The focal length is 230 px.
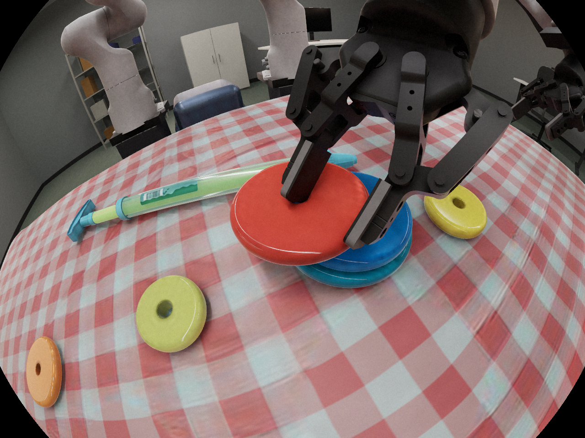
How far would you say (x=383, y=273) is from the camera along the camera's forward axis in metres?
0.15

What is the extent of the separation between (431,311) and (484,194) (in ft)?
0.62

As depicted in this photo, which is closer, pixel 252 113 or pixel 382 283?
pixel 382 283

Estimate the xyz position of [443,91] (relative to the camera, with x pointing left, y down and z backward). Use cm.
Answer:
(-7.2, -6.1, -7.9)

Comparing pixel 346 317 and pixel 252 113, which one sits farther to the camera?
pixel 252 113

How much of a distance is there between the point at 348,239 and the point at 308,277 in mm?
75

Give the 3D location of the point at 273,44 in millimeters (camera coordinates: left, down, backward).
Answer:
(54, -498, -506)

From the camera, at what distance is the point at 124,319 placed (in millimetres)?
155

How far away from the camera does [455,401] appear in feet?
0.29

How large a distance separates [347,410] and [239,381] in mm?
74

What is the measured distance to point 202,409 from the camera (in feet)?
0.35

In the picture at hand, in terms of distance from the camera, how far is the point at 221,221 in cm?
22.6

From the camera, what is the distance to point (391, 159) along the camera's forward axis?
0.10 m

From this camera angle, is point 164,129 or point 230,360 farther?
point 164,129

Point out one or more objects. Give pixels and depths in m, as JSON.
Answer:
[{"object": "long green toy", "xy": [187, 190], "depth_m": 0.229}, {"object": "yellow green disc", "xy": [167, 330], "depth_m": 0.135}]

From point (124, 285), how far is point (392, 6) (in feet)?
1.00

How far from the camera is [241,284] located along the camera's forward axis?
0.576ft

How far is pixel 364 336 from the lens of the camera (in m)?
0.14
